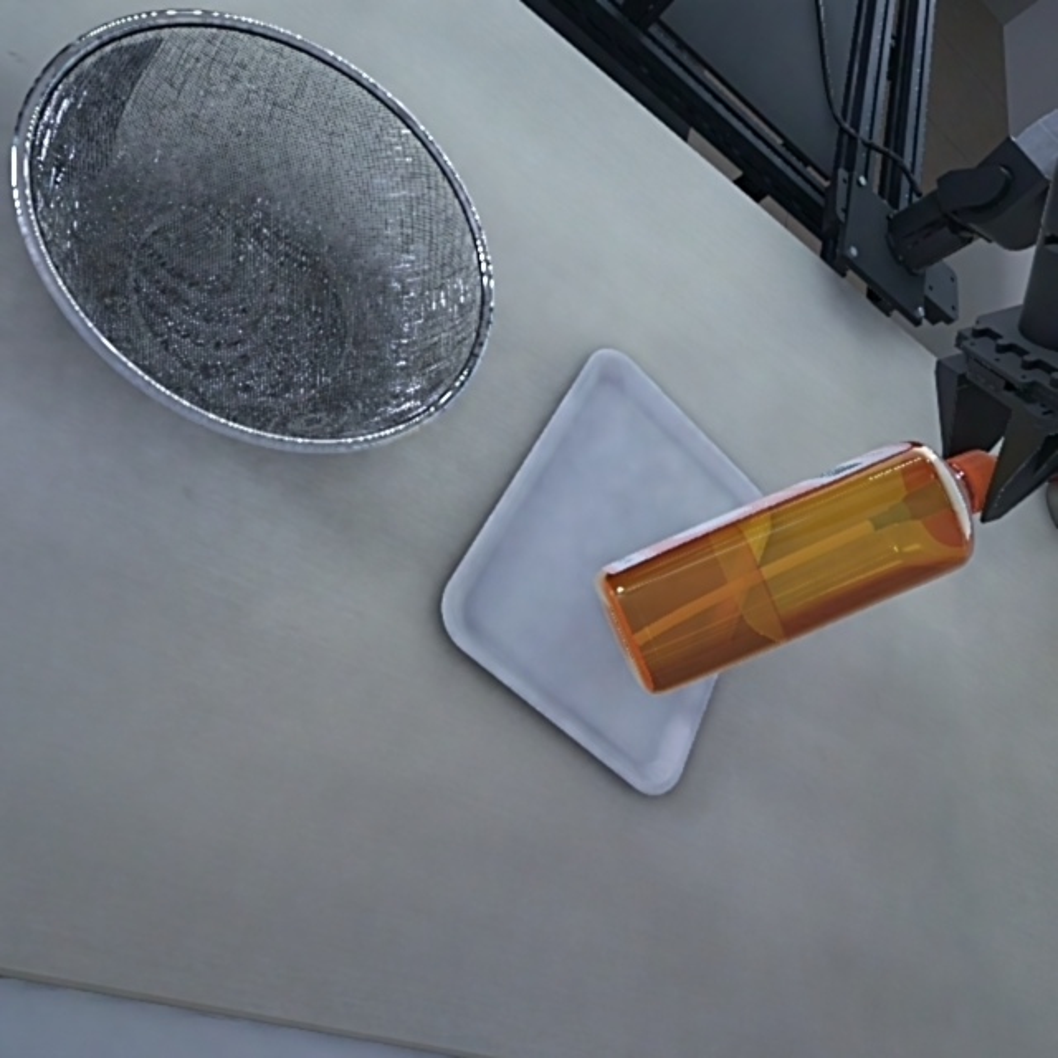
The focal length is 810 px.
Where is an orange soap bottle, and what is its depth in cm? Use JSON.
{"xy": [881, 551], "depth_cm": 43.1}
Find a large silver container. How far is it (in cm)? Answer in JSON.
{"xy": [60, 167], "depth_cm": 35.8}
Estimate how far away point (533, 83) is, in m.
0.619
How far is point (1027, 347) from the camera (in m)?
0.421
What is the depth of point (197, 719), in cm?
37.1
